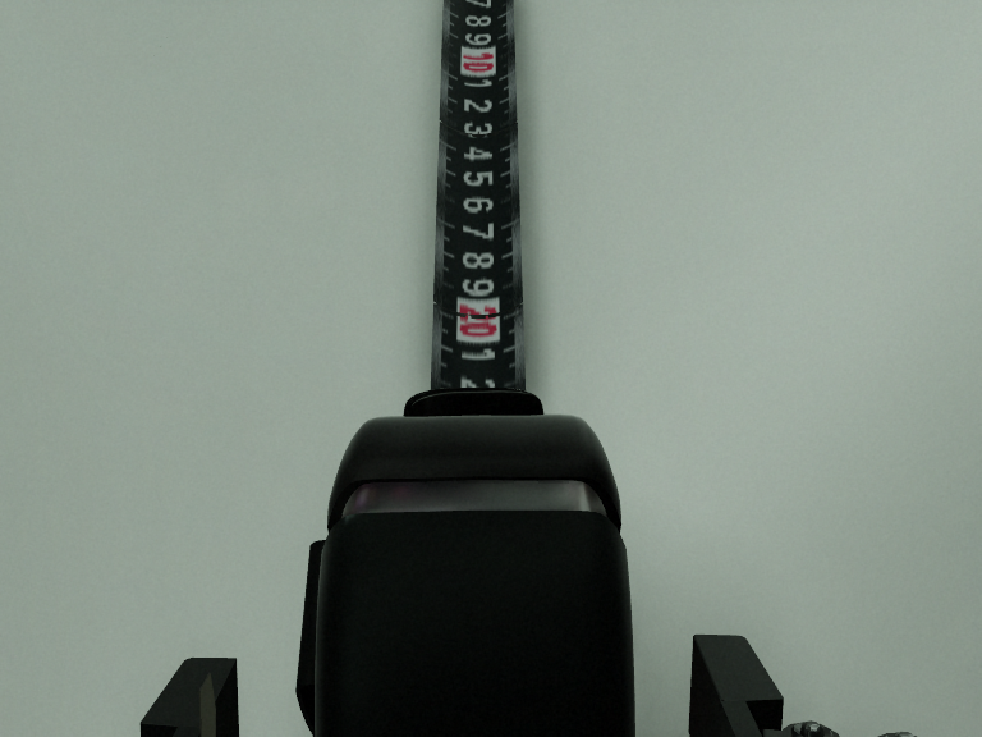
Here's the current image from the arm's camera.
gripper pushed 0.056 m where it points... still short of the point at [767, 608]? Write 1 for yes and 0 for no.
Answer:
1
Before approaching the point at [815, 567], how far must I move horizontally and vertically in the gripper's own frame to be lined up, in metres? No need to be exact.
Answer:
You'd move 0.07 m right and 0.01 m down.
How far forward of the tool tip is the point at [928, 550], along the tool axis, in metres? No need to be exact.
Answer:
0.08 m along the approach axis.
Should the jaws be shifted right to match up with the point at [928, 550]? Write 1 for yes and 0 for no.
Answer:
1
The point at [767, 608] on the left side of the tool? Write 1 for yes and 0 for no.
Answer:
0
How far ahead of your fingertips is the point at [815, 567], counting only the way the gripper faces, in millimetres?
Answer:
Approx. 82 mm.
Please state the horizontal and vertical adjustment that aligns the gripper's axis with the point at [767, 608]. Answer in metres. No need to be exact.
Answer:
Move 0.06 m right and 0.02 m down.
